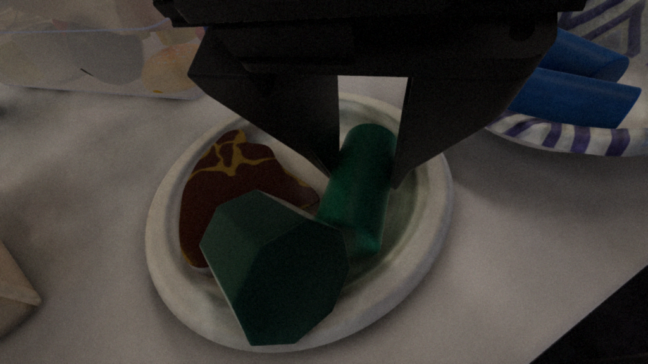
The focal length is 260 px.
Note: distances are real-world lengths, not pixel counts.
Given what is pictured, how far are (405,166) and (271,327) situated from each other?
67 millimetres

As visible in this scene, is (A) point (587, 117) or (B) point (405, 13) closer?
(B) point (405, 13)

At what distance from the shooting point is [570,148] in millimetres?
103

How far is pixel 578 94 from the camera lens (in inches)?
4.65

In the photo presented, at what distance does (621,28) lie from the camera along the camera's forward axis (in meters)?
0.16

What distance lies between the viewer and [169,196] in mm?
135

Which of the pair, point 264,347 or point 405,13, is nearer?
point 405,13

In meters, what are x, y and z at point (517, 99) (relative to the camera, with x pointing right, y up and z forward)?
(0.100, 0.043, 0.132)

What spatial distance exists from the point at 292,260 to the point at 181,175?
4.13 inches

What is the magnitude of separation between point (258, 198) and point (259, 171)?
46mm

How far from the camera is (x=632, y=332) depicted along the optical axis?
2.191 feet

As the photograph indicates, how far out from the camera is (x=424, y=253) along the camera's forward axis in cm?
9.6

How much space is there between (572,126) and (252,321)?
0.452 feet

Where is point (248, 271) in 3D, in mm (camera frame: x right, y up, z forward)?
(-19, -23, 65)

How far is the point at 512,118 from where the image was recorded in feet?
0.37

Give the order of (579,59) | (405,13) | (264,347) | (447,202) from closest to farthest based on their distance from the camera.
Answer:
1. (405,13)
2. (264,347)
3. (447,202)
4. (579,59)

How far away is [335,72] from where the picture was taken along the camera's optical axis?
0.176 feet
